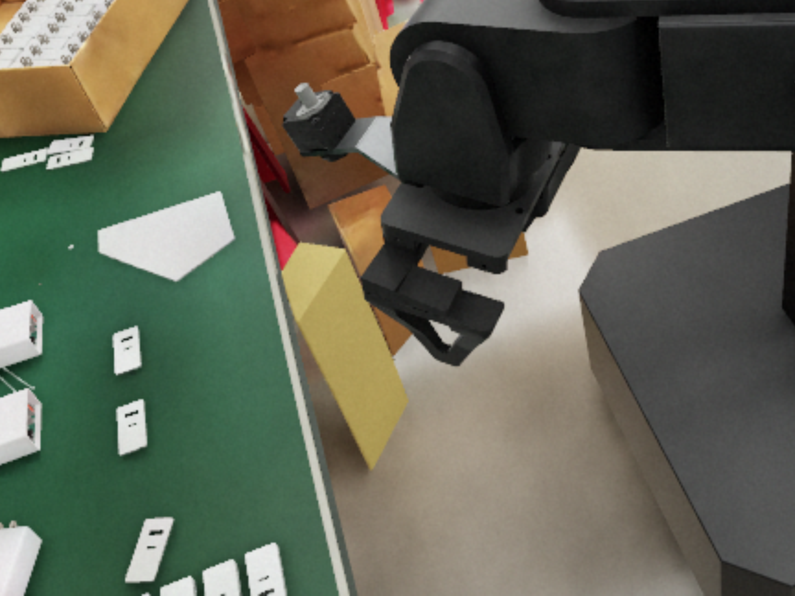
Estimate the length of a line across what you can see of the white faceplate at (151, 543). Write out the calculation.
Actual size ≈ 5.0 cm
Opposite edges: (138, 583), (160, 518)
Size in pixels = √((160 − 138)² + (583 − 518)²) = 69 px
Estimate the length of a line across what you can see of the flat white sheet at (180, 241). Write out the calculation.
Actual size ≈ 11.2 cm
Opposite edges: (120, 261), (229, 225)
Size in pixels = √((229 − 120)² + (261 − 225)²) = 115 px
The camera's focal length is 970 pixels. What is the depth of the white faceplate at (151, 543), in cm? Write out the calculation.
Depth = focal length × actual size / size in pixels = 970 × 5.0 / 69 = 70.3 cm
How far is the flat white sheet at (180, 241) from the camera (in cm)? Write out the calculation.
Depth = focal length × actual size / size in pixels = 970 × 11.2 / 115 = 94.5 cm
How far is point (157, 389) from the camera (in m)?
0.861
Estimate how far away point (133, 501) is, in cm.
78.2
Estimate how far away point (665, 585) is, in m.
1.422
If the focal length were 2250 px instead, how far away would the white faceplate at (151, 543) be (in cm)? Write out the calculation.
Depth = focal length × actual size / size in pixels = 2250 × 5.0 / 69 = 163.0 cm
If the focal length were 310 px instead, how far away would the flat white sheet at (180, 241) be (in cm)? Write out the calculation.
Depth = focal length × actual size / size in pixels = 310 × 11.2 / 115 = 30.2 cm
